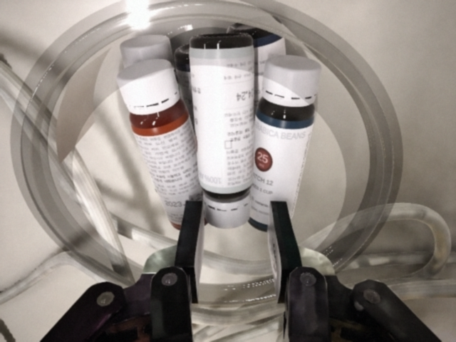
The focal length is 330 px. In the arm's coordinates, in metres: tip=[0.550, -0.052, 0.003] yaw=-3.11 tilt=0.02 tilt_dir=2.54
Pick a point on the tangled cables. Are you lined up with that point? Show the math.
Tangled cables: at (437, 260)
Where the gripper would land: (234, 197)
Gap right in the picture ≈ 0.134 m
Gap up in the picture ≈ -0.070 m
Picture right, in the arm's axes = (cos(yaw), sin(yaw)) = (cos(-3.11), sin(-3.11)) = (-1.000, -0.032)
Picture up, in the arm's axes = (-sin(yaw), cos(yaw)) = (0.032, -1.000)
Move = gap right * picture right + gap up * picture up = 0.134 * (-1.000, -0.032) + (-0.070) * (0.032, -1.000) = (-0.136, 0.066) m
Target = tip + move = (0.550, -0.052) + (-0.136, 0.066) = (0.414, 0.014) m
Length of the move = sqrt((-0.136)^2 + 0.066^2) = 0.151 m
Lined up (within 0.02 m)? 0.151 >= 0.02, so no
